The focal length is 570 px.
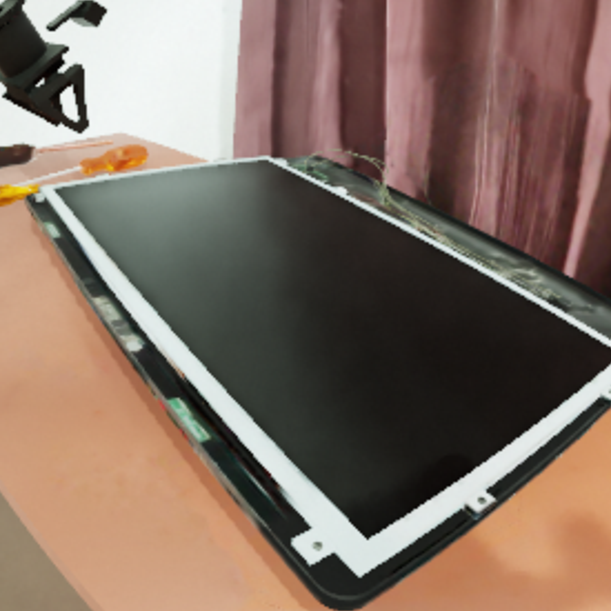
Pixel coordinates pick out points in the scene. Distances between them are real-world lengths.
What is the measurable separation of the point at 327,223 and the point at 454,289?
135 millimetres

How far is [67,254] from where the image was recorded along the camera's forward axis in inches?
15.91

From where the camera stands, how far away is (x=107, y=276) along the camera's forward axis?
0.363 m

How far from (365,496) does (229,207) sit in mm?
326

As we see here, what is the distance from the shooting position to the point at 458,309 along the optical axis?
379 millimetres

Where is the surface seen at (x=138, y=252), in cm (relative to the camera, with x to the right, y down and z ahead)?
(-12.2, -3.9, 40.0)

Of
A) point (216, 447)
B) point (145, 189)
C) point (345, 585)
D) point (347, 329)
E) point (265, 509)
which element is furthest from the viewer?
point (145, 189)

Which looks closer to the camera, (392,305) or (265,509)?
(265,509)

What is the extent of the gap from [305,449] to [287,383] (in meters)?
0.049

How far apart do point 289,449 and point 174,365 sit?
0.277ft

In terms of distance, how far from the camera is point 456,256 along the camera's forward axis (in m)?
0.457

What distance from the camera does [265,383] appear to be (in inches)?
11.36

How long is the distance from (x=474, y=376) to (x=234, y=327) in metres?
0.142

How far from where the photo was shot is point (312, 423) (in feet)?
0.873

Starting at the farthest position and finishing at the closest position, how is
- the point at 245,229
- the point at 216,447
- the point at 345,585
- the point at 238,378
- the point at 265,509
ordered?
the point at 245,229 > the point at 238,378 > the point at 216,447 > the point at 265,509 > the point at 345,585

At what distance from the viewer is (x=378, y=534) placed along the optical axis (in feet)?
0.695

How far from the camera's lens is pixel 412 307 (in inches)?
14.74

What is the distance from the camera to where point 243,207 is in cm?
49.7

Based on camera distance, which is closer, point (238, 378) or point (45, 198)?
point (238, 378)

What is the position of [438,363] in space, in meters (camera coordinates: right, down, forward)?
(0.077, 0.034, 0.321)

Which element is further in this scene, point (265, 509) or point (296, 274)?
point (296, 274)

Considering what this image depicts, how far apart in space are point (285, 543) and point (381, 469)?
5.6 centimetres

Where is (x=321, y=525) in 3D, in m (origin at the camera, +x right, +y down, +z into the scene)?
(0.007, 0.087, 0.213)
